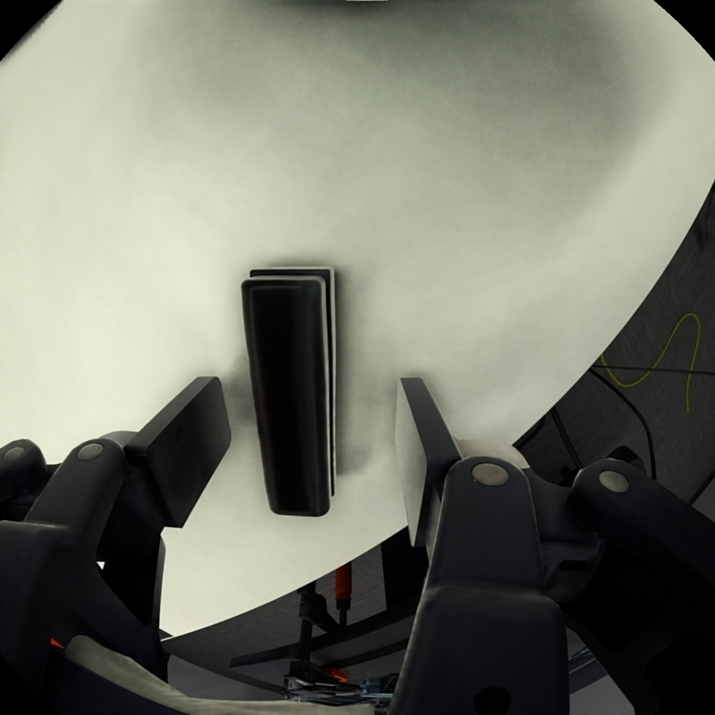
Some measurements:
Measure how much further back the spot at column 659, row 313 is relative to the spot at column 578, row 317.
A. 779 mm B. 1288 mm
A

Would you say the spot at column 376, row 551 or the spot at column 539, row 318 is farther from the camera?
A. the spot at column 539, row 318 B. the spot at column 376, row 551
B

So is the spot at column 214, row 273 further from the camera than 100 mm, would you say?
A. No B. Yes
A

Find the real distance, not the image one, between the black rectangular block at column 297, row 448 and the spot at column 610, row 251.
A. 112 mm B. 467 mm C. 229 mm
A

How far is the black rectangular block at column 297, row 448 from where the picture was taken?
A. 73 mm B. 48 mm
A

Roughly how far is the spot at column 659, row 313 from the spot at column 580, row 167 in the actual scene?
A. 1395 mm B. 2370 mm
A

